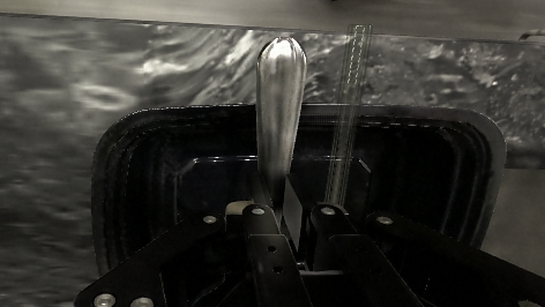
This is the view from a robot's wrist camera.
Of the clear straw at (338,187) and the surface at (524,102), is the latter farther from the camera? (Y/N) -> Y
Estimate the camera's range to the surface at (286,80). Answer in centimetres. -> 15.2
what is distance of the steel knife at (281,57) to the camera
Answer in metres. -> 0.149
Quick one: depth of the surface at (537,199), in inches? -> 20.0
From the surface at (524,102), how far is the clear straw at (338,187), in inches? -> 6.6
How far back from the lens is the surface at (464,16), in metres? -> 1.207
